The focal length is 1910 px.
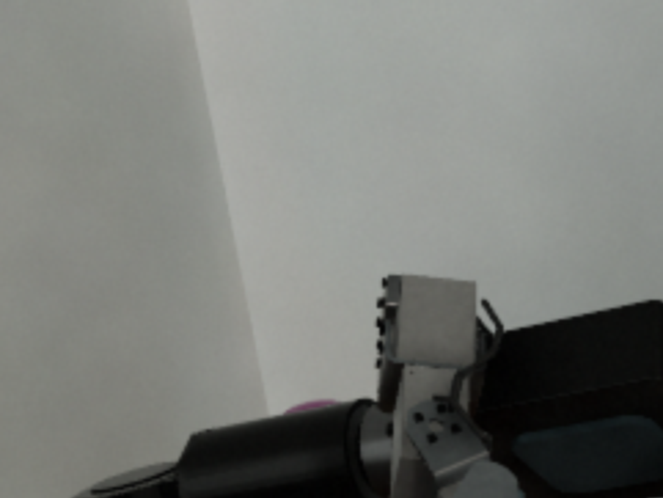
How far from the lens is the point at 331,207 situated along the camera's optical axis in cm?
119.5

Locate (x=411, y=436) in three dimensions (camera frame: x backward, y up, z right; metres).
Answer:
(-0.694, -0.067, 0.029)

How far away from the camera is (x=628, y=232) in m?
1.03

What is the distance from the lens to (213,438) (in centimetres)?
85.6

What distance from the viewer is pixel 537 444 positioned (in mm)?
761

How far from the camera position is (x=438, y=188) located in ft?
3.68

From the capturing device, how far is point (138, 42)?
1.18 m

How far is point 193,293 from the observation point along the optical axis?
4.122ft

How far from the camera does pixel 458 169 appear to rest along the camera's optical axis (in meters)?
1.10

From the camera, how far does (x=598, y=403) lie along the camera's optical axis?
73.3cm
